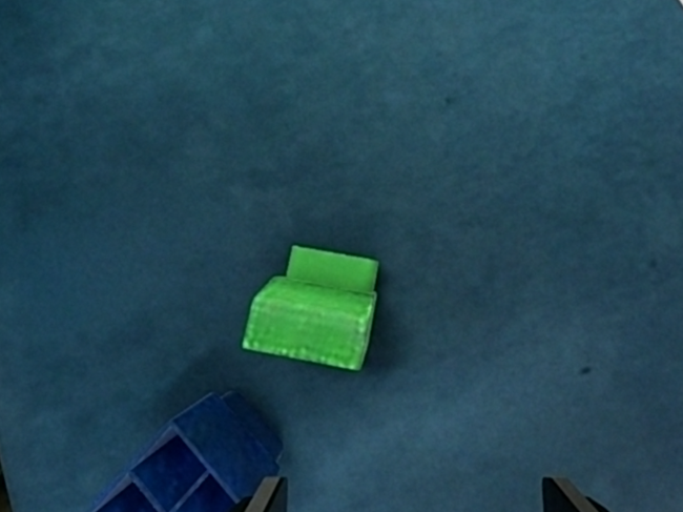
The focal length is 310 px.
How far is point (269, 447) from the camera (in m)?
0.20
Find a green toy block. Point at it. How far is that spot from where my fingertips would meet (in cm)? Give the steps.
Where the fingertips would meet: pixel (413, 493), depth ≈ 11.0 cm
Green toy block: pixel (313, 310), depth ≈ 16.5 cm
Forward = object depth - fingertip depth = 16.5 - 11.0 = 5.5 cm
Right of the fingertips ≈ -4.7 cm
Down from the fingertips ≈ -5.0 cm
Distance = sqrt(forward^2 + right^2 + down^2) = sqrt(5.5^2 + (-4.7)^2 + (-5.0)^2) = 8.8 cm
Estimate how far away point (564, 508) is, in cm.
9.2
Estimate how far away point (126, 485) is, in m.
0.17
